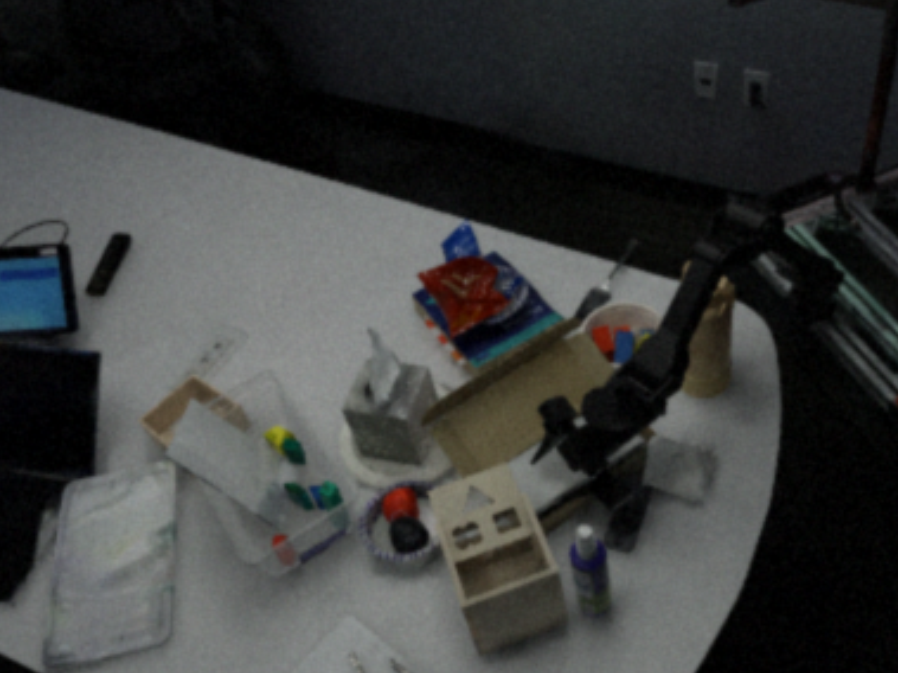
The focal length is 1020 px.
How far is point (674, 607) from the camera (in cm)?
146.9
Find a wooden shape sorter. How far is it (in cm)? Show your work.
Location: (494, 595)
Edge pixels: (470, 476), (526, 637)
Size in pixels = √((526 - 470)² + (637 - 476)²) = 170 px
Real size ≈ 24.2 cm
Distance = focal length × real size / size in pixels = 1020 × 24.2 / 170 = 145.2 cm
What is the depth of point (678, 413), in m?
1.707
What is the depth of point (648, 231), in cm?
317.7
